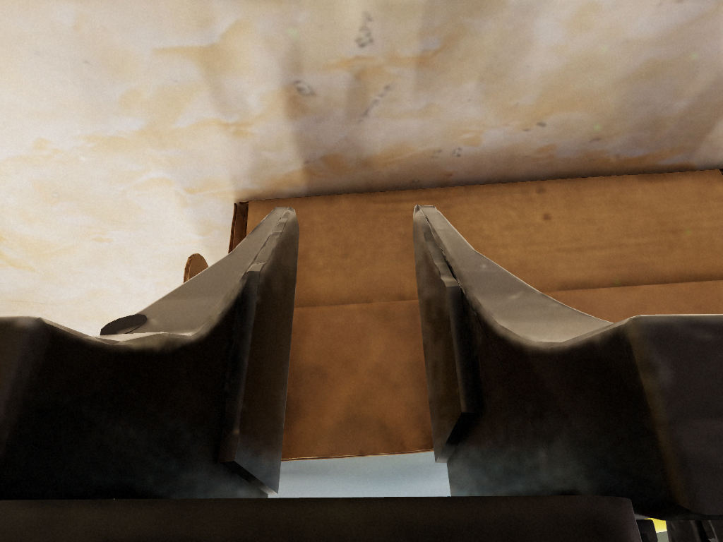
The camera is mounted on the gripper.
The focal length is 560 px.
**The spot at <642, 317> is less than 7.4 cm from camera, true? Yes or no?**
yes

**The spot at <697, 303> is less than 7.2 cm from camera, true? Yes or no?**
no

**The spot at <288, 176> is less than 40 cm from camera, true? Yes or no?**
yes

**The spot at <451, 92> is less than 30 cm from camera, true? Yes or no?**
yes

